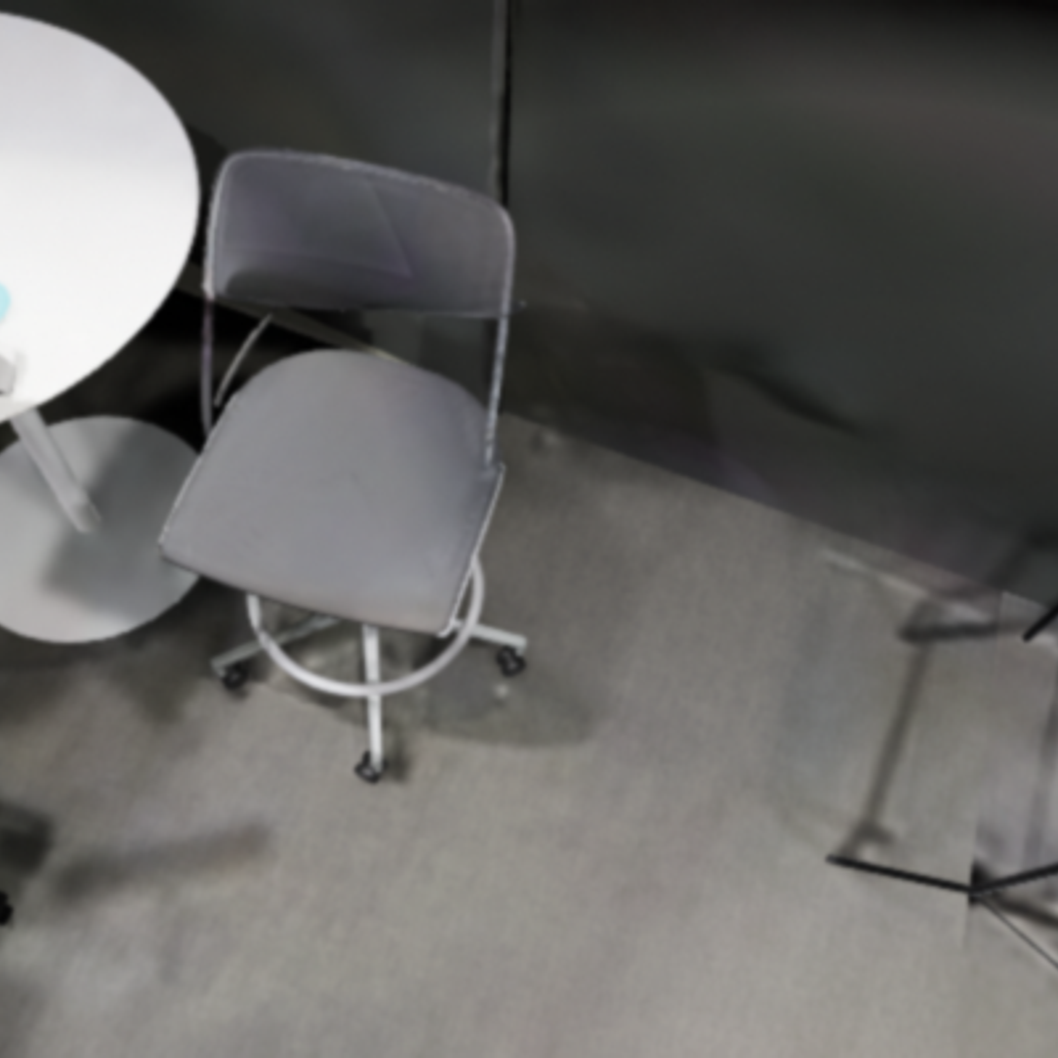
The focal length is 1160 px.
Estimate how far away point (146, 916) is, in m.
2.365
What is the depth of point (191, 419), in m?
2.919
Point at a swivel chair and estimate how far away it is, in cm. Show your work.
Location: (374, 535)
Opposite edges: (195, 465), (505, 465)
Apparent size = 505 - 195 = 310 px
True size ≈ 52.5 cm
Distance from the camera = focal length * true size / apparent size = 1160 * 52.5 / 310 = 196.5 cm
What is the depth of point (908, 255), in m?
2.122
